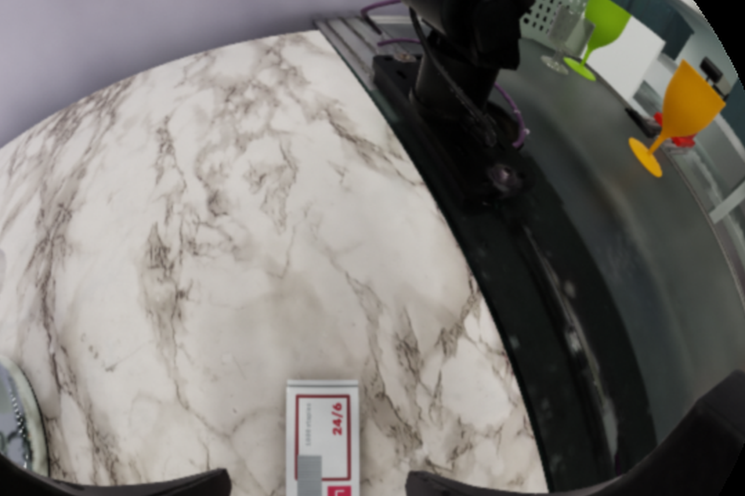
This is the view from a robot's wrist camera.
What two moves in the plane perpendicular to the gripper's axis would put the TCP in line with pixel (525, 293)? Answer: Aligning the claw with pixel (525, 293) in the end effector's frame takes 5.5 inches to the right and 1.3 inches up.
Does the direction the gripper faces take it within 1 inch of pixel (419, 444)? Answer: no
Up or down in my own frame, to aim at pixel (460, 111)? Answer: The gripper, to aim squarely at pixel (460, 111), must move in the image up.
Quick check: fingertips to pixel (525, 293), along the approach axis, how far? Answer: The approach depth from the fingertips to pixel (525, 293) is about 3.8 inches.
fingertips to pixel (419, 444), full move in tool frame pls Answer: In the gripper frame, the offset from the fingertips to pixel (419, 444) is 2.1 inches to the right, 1.3 inches down and 1.6 inches forward.
